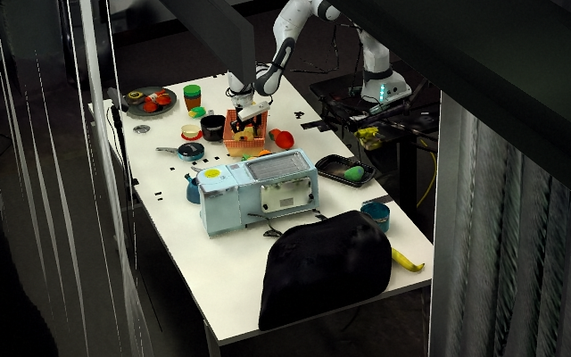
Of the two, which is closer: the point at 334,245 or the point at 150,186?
the point at 334,245

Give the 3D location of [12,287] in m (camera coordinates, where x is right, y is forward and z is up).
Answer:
(-1.278, 5.662, -0.512)

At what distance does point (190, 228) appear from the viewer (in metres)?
4.670

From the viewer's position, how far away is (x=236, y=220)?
4602mm

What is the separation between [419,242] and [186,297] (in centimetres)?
142.5

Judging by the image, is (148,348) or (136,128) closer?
(148,348)

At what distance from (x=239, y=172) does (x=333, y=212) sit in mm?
408

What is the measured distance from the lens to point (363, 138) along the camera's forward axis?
5111 millimetres

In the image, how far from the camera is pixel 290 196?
4616mm

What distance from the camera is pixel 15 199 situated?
247.94 inches

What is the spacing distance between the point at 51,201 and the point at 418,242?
244.4cm

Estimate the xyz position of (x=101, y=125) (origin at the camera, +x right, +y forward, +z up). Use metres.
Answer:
(-0.512, 3.358, 0.148)

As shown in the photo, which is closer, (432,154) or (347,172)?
(347,172)

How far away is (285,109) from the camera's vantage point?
213.67 inches

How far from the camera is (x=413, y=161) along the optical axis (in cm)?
556.5

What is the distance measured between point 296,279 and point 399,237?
23.26 inches

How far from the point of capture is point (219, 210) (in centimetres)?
455.3
